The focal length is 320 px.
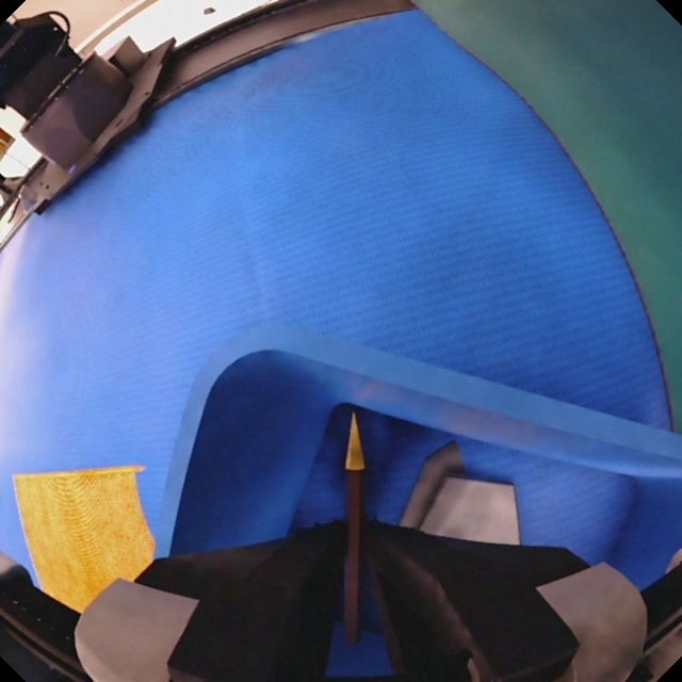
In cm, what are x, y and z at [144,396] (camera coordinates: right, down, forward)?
(-11.2, 3.2, 15.7)

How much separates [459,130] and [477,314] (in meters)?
0.102

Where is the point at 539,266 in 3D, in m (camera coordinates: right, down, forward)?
(0.084, -0.031, 0.115)

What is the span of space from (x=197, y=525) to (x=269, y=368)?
0.045m

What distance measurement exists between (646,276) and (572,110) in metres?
0.094

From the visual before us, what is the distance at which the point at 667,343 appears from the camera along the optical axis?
0.290 feet

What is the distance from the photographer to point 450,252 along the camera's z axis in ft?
0.417

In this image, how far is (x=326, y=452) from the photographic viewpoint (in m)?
0.129

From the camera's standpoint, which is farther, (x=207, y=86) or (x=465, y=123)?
(x=207, y=86)

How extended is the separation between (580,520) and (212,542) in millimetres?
138

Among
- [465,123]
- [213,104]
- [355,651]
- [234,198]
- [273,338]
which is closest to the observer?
[273,338]

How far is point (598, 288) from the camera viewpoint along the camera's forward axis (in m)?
0.107

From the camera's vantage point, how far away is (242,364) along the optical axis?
0.065 metres

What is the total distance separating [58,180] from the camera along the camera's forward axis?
8.72 inches

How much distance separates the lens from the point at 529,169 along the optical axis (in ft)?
0.404

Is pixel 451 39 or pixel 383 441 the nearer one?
pixel 383 441

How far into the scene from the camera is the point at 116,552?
0.463 feet

